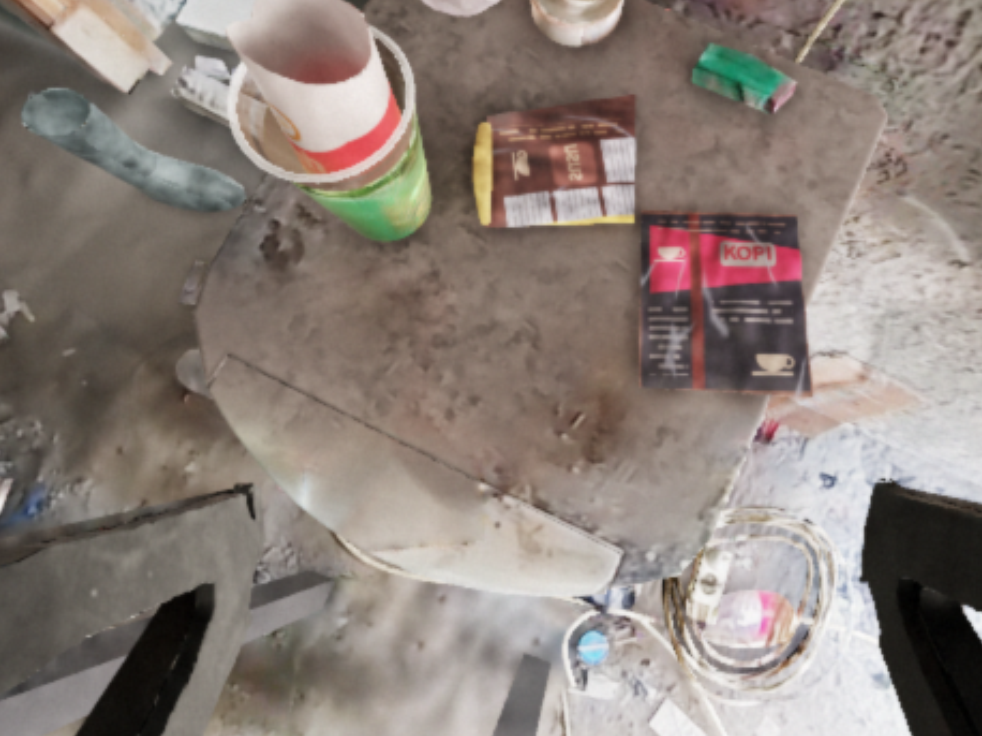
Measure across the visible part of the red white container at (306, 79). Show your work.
Real span ≈ 4.6 cm
Edge pixels: (267, 102), (374, 40)
Apparent span = √((374 - 267)² + (102 - 40)²) = 124 px
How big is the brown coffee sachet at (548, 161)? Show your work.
Real span ≈ 8.9 cm
Edge pixels: (473, 164), (634, 158)
Apparent span = √((634 - 473)² + (164 - 158)²) = 161 px
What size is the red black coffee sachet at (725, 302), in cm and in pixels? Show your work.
Real span ≈ 9.9 cm
Edge pixels: (724, 392), (728, 212)
Apparent span = √((728 - 724)² + (392 - 212)²) = 180 px
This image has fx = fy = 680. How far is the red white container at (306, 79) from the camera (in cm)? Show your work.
Distance = focal length · real span / apparent span = 680 · 4.6 / 124 = 25.2 cm
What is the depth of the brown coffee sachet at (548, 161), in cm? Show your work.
Distance = focal length · real span / apparent span = 680 · 8.9 / 161 = 37.6 cm
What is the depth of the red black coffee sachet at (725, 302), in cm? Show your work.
Distance = focal length · real span / apparent span = 680 · 9.9 / 180 = 37.4 cm
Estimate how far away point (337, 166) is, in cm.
28.2
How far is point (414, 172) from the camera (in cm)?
31.7
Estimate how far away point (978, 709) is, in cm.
7.4
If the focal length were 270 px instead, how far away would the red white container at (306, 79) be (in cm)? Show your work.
Distance = focal length · real span / apparent span = 270 · 4.6 / 124 = 10.0 cm
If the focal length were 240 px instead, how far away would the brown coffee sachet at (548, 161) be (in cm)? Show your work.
Distance = focal length · real span / apparent span = 240 · 8.9 / 161 = 13.3 cm
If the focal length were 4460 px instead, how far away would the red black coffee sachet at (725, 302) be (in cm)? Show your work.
Distance = focal length · real span / apparent span = 4460 · 9.9 / 180 = 245.3 cm
